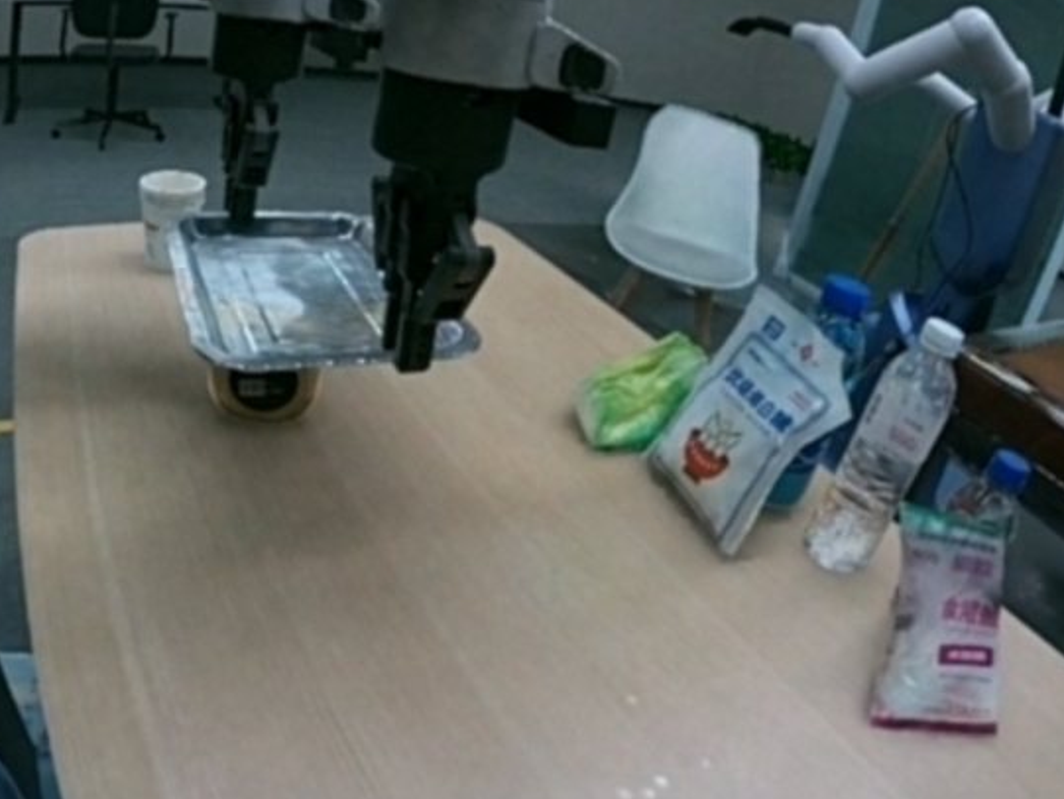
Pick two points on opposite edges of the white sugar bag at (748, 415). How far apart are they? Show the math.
Physical span ≈ 17.3 cm
Endpoints: (682, 495), (819, 332)
Apparent span = √((819 − 682)² + (495 − 332)²) = 213 px
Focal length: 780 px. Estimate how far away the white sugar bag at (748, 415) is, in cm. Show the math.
Depth = focal length × physical span / apparent span = 780 × 17.3 / 213 = 63.4 cm
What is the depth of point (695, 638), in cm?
49.7
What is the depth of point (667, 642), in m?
0.489
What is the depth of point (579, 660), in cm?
45.9
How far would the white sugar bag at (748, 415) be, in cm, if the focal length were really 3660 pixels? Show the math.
Depth = focal length × physical span / apparent span = 3660 × 17.3 / 213 = 297.3 cm
